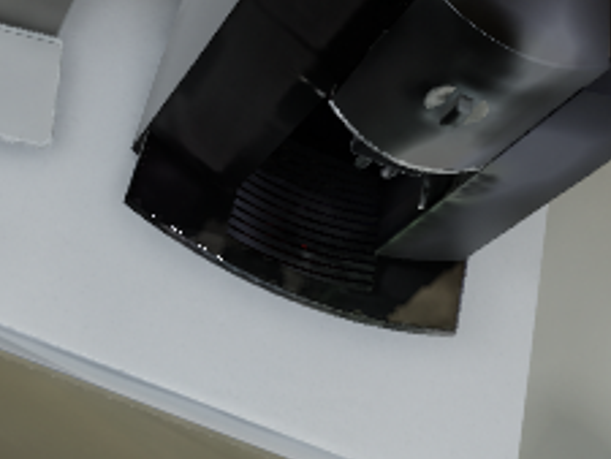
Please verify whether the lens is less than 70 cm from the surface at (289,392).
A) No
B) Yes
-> A
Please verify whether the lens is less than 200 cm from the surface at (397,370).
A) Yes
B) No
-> A
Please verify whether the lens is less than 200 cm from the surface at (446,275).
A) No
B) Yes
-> B
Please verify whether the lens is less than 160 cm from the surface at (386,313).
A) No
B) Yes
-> B
